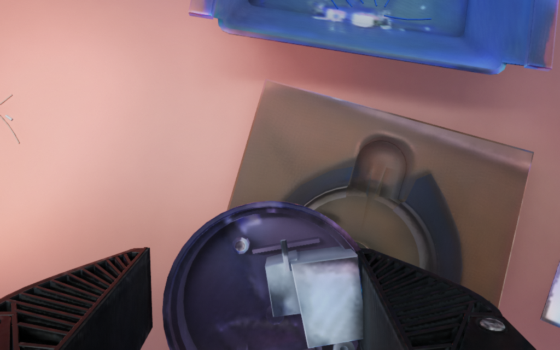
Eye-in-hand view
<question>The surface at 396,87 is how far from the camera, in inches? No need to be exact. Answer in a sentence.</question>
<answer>The range from the camera to the surface at 396,87 is 9 inches.</answer>
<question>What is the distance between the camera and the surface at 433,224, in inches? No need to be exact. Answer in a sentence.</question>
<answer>Relative to the camera, the surface at 433,224 sits at a depth of 7 inches.</answer>
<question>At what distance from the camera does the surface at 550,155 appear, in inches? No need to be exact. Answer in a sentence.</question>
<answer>The surface at 550,155 has a depth from the camera of 8 inches.</answer>
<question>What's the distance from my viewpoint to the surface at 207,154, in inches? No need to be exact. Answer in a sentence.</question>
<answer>The z-distance from the camera to the surface at 207,154 is 8 inches.</answer>
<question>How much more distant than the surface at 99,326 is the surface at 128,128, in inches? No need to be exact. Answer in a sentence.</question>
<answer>Depth-wise, the surface at 128,128 exceeds the surface at 99,326 by 5 inches.</answer>
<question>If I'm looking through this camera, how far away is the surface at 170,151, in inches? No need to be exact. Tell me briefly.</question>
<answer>The camera depth at the surface at 170,151 is 8 inches.</answer>
